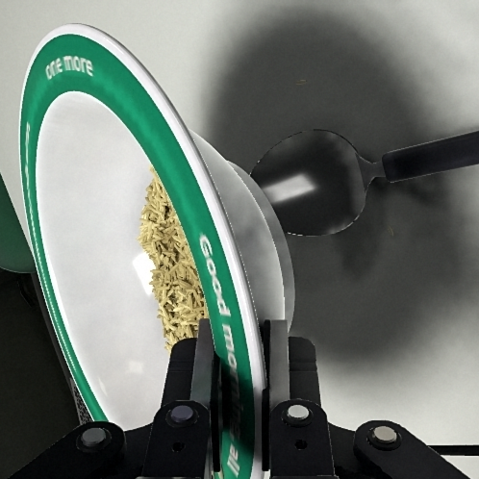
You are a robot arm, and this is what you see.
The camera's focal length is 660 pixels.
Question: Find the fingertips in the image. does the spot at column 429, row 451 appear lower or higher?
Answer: lower

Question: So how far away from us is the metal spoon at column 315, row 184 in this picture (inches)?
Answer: 11.0 in

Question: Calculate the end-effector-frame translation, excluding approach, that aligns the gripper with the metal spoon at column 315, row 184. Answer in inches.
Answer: right: 1.1 in, up: 0.3 in

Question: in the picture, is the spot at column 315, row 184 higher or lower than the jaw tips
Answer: higher

